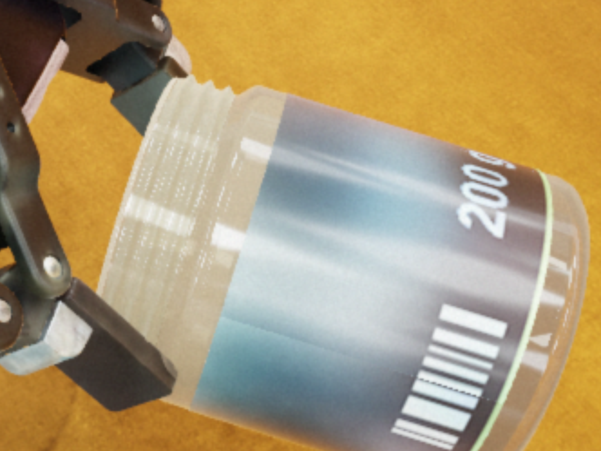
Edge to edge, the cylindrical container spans 4 inches.
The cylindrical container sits 9 inches from the camera.
